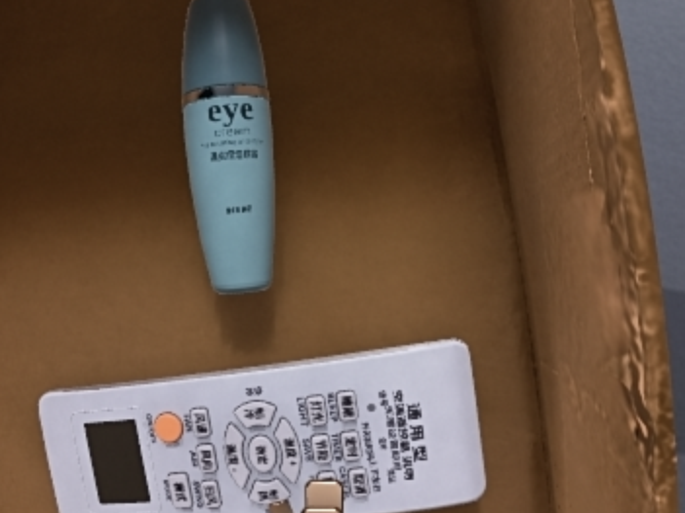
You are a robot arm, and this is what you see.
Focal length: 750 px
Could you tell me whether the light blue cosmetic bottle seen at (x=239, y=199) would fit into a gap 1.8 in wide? Yes
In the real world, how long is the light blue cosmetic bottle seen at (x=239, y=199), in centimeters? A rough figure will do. 6
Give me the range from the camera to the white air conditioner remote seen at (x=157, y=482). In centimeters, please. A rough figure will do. 21
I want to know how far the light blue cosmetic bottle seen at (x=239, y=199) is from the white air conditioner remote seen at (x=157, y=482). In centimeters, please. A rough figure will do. 9
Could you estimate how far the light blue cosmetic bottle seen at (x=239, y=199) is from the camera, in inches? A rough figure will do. 8
